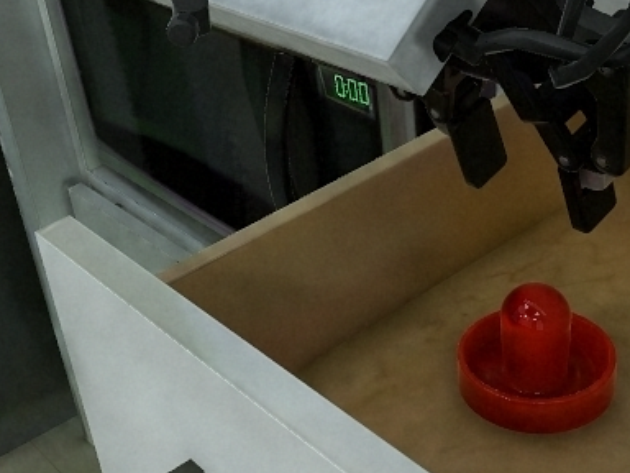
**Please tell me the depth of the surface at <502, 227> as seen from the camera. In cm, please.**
64.9 centimetres.

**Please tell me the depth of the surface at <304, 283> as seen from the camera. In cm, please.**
55.5 centimetres.

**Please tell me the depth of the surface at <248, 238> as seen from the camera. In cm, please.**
52.0 centimetres.

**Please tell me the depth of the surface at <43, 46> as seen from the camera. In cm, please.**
121.1 centimetres.

